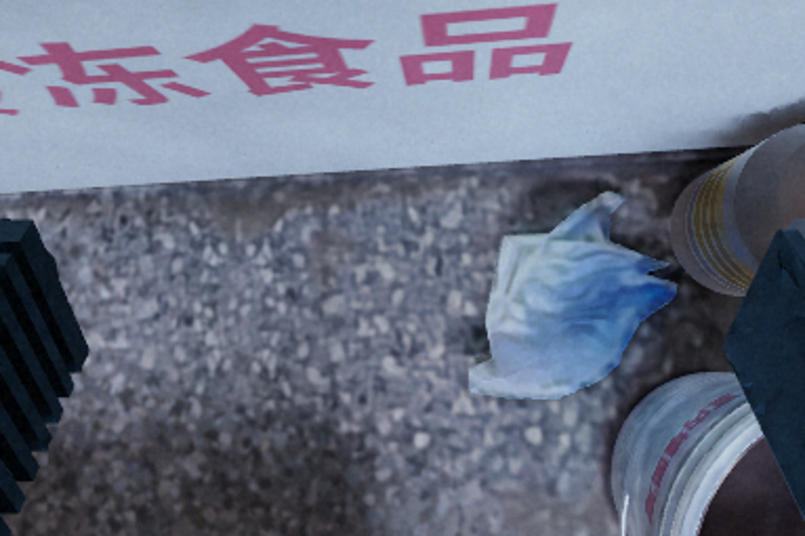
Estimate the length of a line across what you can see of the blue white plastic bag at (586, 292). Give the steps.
True size ≈ 23.4 cm
Opposite edges: (487, 335), (663, 260)
Size in the image = √((663 - 487)² + (335 - 260)²) = 191 px
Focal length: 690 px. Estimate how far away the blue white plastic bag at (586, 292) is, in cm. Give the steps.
Depth = focal length × true size / size in the image = 690 × 23.4 / 191 = 84.5 cm
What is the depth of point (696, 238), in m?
0.757
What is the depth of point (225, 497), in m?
0.883
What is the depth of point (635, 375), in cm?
84.9
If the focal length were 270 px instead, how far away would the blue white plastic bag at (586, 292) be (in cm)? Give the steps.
Depth = focal length × true size / size in the image = 270 × 23.4 / 191 = 33.1 cm
